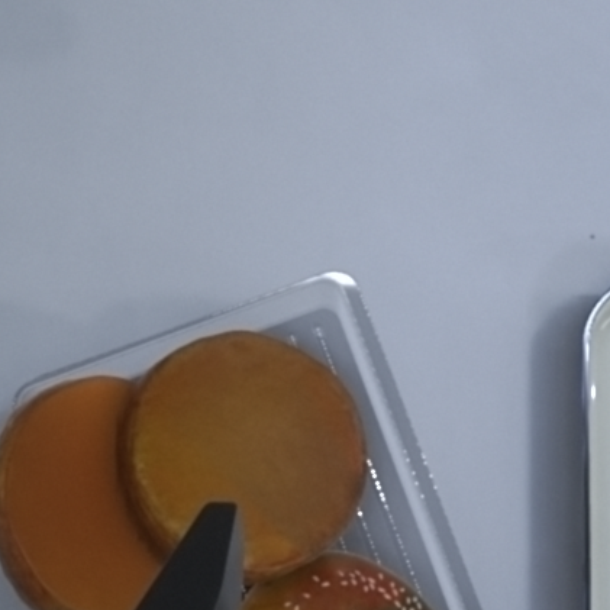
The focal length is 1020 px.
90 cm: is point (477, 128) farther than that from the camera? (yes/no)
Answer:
no
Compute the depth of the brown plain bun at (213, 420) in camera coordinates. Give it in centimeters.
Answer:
Estimated at 39 cm.
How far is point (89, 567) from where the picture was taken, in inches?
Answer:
14 in from the camera.
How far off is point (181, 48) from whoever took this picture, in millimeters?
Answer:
Estimated at 456 mm.
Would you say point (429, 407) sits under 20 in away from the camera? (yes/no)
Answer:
yes
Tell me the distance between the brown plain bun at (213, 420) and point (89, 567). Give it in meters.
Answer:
Roughly 0.07 m in a straight line.
